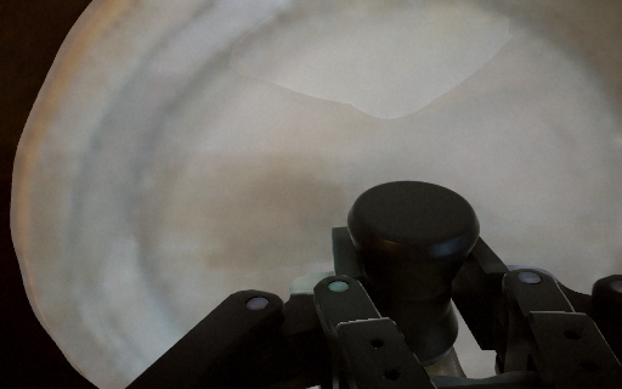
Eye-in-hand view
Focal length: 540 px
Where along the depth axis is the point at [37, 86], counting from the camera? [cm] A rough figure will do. 19
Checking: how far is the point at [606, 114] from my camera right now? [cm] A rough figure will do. 18
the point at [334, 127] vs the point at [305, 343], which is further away point at [334, 127]
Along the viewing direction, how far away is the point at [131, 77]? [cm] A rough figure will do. 15
